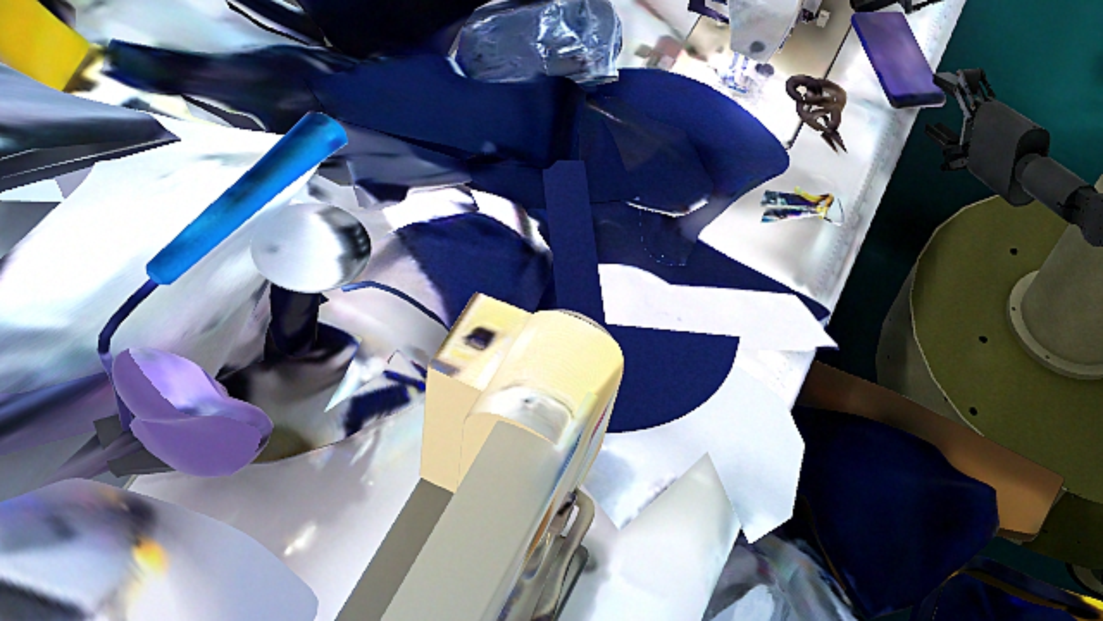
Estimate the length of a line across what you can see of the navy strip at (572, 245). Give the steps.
Real size ≈ 4.9 cm
Edge pixels: (551, 248), (594, 243)
Size in the image = √((594 - 551)² + (248 - 243)²) = 43 px
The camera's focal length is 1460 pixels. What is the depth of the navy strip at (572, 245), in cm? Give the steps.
Distance from the camera = focal length · real size / size in the image = 1460 · 4.9 / 43 = 166.4 cm
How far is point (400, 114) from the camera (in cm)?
166.9
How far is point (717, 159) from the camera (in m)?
1.737
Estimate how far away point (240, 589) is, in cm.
127.7
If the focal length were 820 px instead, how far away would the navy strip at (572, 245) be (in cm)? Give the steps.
Distance from the camera = focal length · real size / size in the image = 820 · 4.9 / 43 = 93.4 cm
